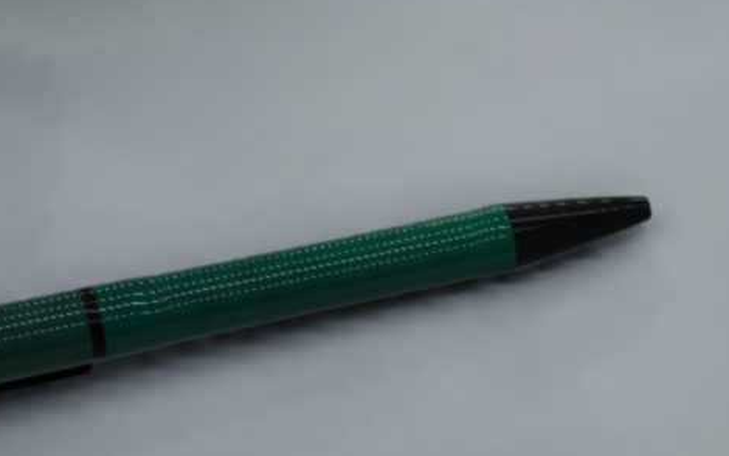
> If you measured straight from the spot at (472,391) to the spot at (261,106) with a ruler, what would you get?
Approx. 0.068 m.
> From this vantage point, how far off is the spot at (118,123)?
Approx. 0.692 m.
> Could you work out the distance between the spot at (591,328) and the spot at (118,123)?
Approx. 0.087 m.
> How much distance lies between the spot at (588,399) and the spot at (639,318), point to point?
Approx. 0.017 m.
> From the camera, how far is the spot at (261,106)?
Approx. 0.693 m.
